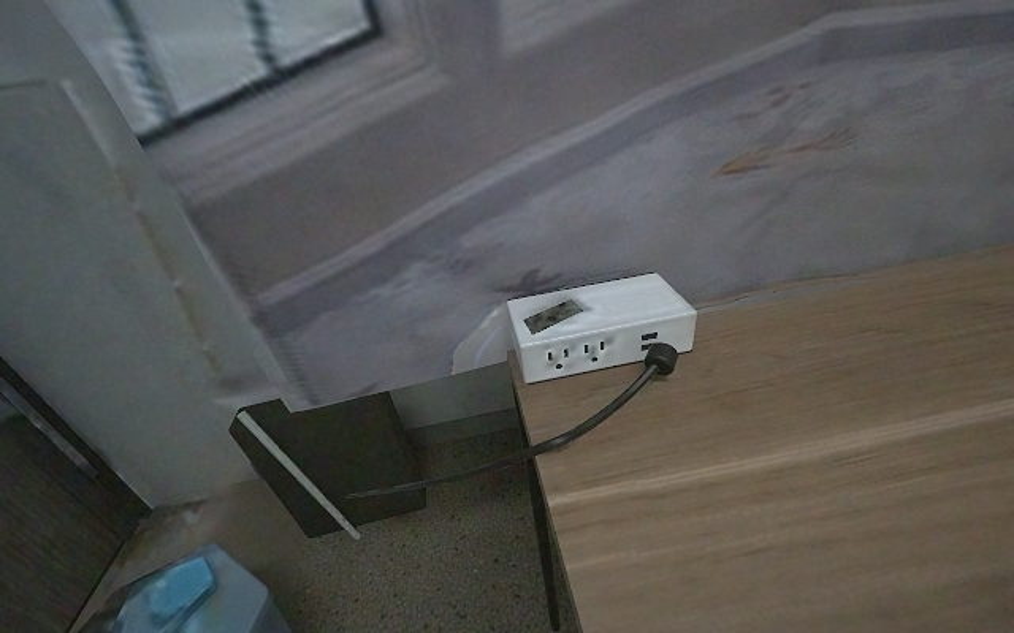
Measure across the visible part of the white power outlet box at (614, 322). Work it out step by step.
Physical size: about 14.3 cm
Edges: (513, 343), (692, 307)
Size in the image = sqrt((692 - 513)^2 + (343 - 307)^2) = 183 px
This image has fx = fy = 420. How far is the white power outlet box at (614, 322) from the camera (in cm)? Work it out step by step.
Depth = focal length * physical size / size in the image = 420 * 14.3 / 183 = 32.8 cm
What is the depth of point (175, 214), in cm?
92.2
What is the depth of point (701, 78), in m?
0.31
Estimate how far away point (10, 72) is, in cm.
75.8
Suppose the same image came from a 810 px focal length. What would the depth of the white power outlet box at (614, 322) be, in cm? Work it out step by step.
Depth = focal length * physical size / size in the image = 810 * 14.3 / 183 = 63.3 cm
